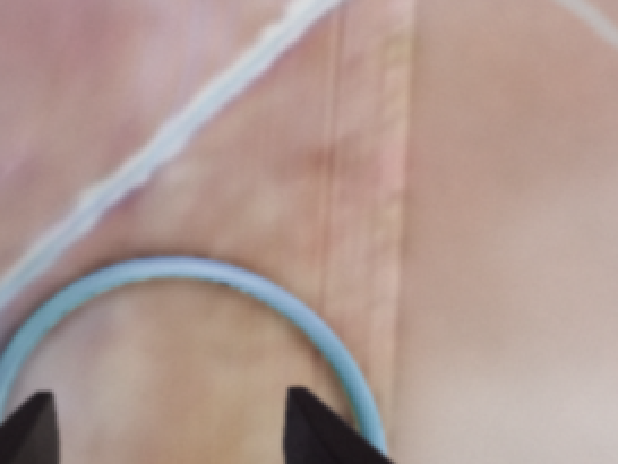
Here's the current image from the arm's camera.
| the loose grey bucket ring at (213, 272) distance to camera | 43.5 cm |
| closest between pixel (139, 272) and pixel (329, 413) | pixel (329, 413) |
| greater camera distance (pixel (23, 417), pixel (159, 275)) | pixel (159, 275) |
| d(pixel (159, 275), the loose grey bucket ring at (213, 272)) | 3.6 cm |
